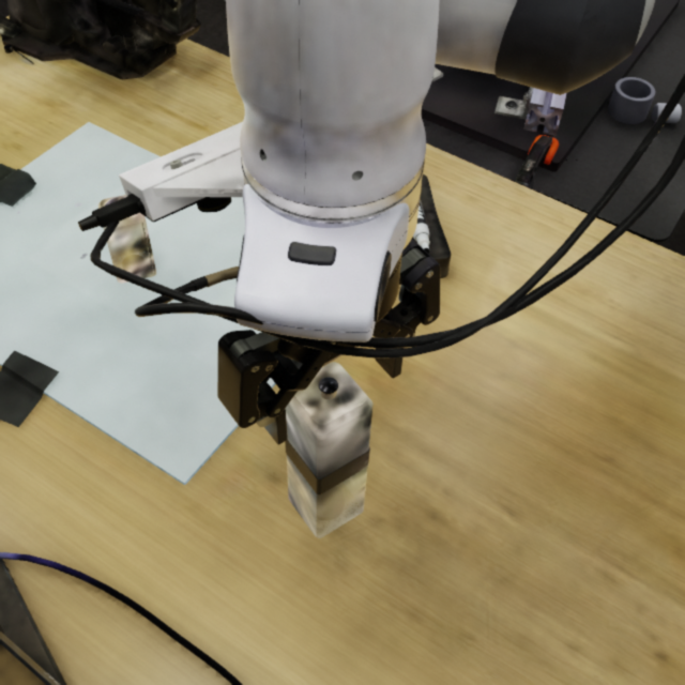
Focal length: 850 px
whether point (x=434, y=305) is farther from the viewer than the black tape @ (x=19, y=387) nope
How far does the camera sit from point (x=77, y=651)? 59.9 cm
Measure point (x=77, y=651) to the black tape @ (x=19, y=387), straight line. 24.6 cm
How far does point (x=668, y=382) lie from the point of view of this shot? 76.3 cm
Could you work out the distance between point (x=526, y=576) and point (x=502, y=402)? 16.0 cm
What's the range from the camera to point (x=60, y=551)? 64.6 cm
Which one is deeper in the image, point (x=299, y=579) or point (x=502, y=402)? point (x=502, y=402)
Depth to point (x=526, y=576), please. 64.3 cm
